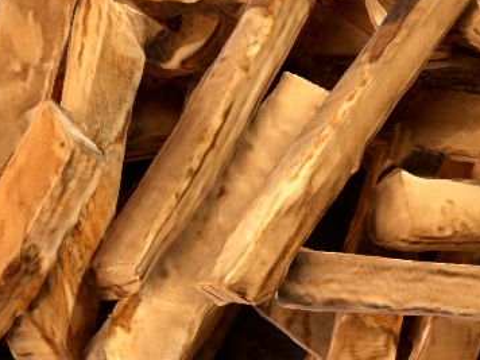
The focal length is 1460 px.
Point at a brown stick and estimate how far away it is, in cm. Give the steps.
Pixel: (399, 290)
Endpoints: (422, 315), (427, 261)
Apparent span = √((427 − 422)² + (315 − 261)²) = 54 px
Real span ≈ 2.4 cm
Depth = focal length × real span / apparent span = 1460 × 2.4 / 54 = 64.9 cm
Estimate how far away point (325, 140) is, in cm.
65.5
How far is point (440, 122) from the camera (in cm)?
70.7
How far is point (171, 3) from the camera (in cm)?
74.4
